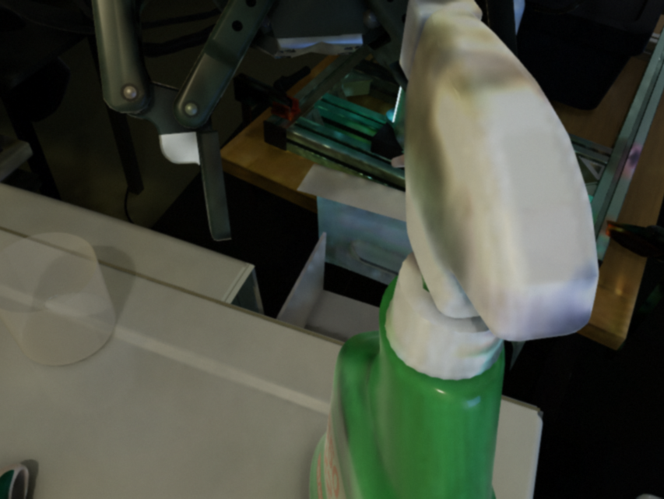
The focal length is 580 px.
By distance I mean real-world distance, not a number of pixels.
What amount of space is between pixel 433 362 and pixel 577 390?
155.7 centimetres

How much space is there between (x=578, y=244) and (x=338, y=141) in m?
0.767

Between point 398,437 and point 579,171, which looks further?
point 398,437

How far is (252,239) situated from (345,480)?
165.0 cm

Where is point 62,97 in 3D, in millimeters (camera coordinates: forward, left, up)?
(1696, 777, 439)

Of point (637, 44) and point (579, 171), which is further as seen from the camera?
point (637, 44)

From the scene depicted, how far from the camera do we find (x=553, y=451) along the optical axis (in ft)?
4.620

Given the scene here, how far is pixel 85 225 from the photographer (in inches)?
17.47

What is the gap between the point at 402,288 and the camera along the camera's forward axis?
0.141m

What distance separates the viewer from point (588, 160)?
0.857m

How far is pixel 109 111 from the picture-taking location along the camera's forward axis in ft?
5.690

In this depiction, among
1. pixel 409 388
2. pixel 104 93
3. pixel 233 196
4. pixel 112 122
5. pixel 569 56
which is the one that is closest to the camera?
pixel 409 388

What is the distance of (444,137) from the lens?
0.113m

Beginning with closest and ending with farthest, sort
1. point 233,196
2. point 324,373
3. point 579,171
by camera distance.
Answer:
1. point 579,171
2. point 324,373
3. point 233,196

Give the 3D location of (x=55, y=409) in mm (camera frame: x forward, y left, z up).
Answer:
(345, 162, -94)

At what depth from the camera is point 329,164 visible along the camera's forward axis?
85.9 cm

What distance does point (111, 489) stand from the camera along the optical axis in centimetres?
31.6

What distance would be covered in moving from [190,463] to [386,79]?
767mm

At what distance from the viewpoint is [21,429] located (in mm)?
336

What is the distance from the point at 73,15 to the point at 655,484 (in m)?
1.888

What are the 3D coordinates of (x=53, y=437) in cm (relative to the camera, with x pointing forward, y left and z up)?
(33.4, 15.8, -10.6)

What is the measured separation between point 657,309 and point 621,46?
3.843 feet
